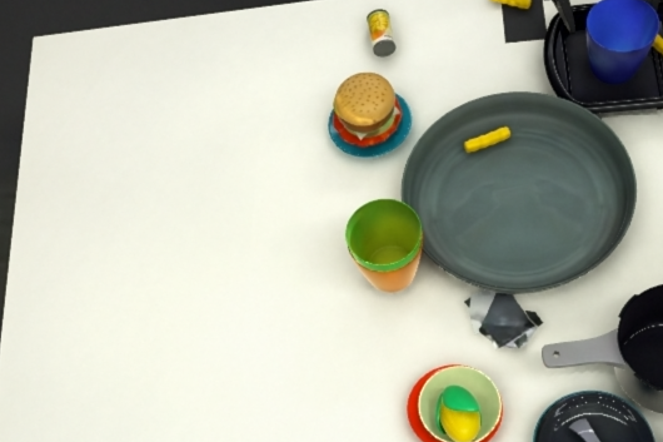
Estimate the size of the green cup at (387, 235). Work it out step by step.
Actual size ~ 7.9 cm
Opposite edges: (345, 235), (421, 235)
Size in the image = 421 - 345 = 76 px
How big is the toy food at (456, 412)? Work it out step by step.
Actual size ~ 5.0 cm
Opposite edges: (436, 402), (481, 425)
Size in the image = sqrt((481 - 436)**2 + (425 - 402)**2) = 51 px
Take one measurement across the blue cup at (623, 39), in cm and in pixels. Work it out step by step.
Actual size ~ 7.8 cm
Opposite edges: (586, 39), (655, 39)
Size in the image = 655 - 586 = 69 px
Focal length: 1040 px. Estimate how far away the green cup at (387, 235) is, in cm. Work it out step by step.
Depth = focal length * actual size / size in the image = 1040 * 7.9 / 76 = 108.1 cm
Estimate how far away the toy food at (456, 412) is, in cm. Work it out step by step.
Depth = focal length * actual size / size in the image = 1040 * 5.0 / 51 = 102.0 cm
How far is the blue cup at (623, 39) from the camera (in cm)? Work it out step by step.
Depth = focal length * actual size / size in the image = 1040 * 7.8 / 69 = 117.6 cm
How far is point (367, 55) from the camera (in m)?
1.276
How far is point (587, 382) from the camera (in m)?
1.056
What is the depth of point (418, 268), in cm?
114.0
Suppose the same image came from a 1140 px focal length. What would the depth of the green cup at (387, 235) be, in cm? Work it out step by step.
Depth = focal length * actual size / size in the image = 1140 * 7.9 / 76 = 118.5 cm
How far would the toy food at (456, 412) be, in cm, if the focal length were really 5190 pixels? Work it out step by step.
Depth = focal length * actual size / size in the image = 5190 * 5.0 / 51 = 508.8 cm
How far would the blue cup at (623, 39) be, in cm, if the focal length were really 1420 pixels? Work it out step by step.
Depth = focal length * actual size / size in the image = 1420 * 7.8 / 69 = 160.5 cm
